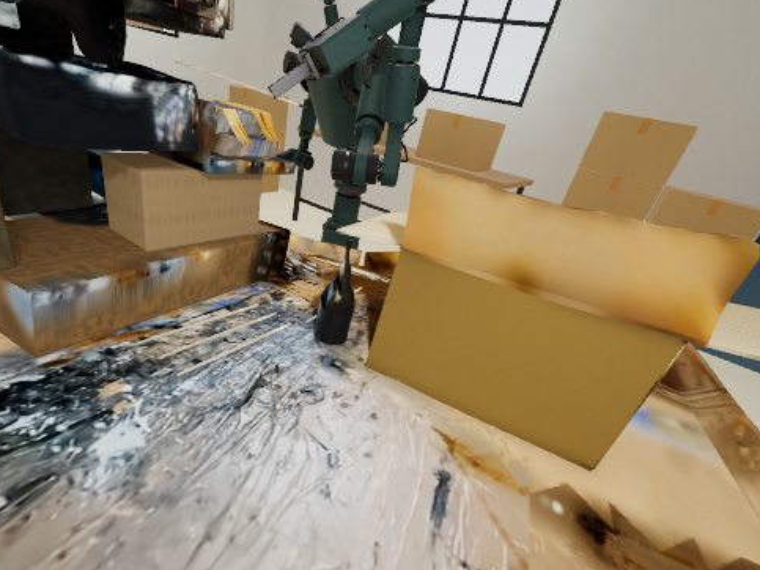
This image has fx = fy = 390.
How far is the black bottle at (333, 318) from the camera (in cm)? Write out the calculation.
Real size ≈ 9.6 cm
Edges: (329, 344), (341, 278)
Size in the image = √((341 − 329)² + (344 − 278)²) = 67 px
Depth = focal length × real size / size in the image = 390 × 9.6 / 67 = 55.9 cm
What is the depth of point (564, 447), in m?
0.449
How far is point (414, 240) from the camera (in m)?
0.435
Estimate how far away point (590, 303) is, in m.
0.376
